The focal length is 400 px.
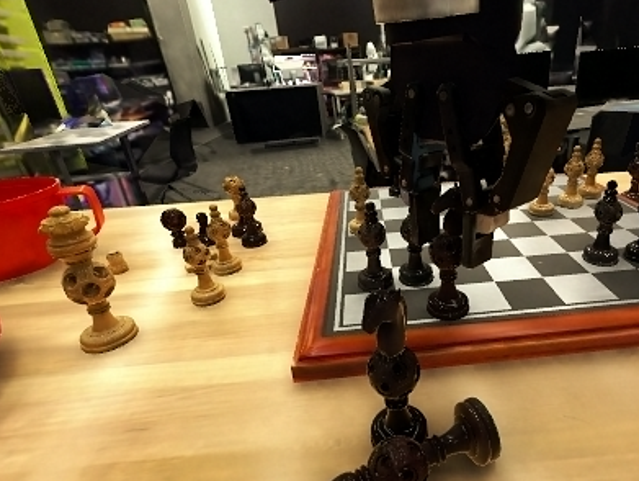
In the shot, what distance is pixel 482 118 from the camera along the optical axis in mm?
192

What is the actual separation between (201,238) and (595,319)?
1.346ft

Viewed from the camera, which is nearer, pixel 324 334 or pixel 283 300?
pixel 324 334

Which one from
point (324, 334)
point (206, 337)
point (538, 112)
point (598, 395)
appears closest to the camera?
point (538, 112)

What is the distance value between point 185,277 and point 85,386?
14.8cm

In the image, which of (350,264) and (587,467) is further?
(350,264)

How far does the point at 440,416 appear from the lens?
0.709 feet

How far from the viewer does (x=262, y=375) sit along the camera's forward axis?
27.7cm

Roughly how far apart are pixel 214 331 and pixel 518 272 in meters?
0.247

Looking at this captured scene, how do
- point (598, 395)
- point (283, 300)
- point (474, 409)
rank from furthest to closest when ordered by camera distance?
point (283, 300) → point (598, 395) → point (474, 409)

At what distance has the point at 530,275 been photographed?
0.978 feet

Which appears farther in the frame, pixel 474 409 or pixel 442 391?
pixel 442 391

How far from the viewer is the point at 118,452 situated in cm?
24.1

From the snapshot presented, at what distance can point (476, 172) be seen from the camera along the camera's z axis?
201 millimetres

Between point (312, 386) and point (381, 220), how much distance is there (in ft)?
0.790

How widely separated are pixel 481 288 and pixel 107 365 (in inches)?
10.81

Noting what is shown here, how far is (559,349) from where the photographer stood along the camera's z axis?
0.777 ft

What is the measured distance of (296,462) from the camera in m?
0.210

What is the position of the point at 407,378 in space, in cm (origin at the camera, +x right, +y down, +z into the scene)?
(4.2, 6.4, 17.9)

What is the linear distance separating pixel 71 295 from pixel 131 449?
12.5 centimetres

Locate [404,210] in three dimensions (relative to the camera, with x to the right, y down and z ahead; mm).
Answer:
(106, -36, 476)

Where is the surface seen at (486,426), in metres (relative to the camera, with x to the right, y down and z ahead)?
(0.078, 0.086, 0.173)

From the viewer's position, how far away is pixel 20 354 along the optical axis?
34.9 centimetres
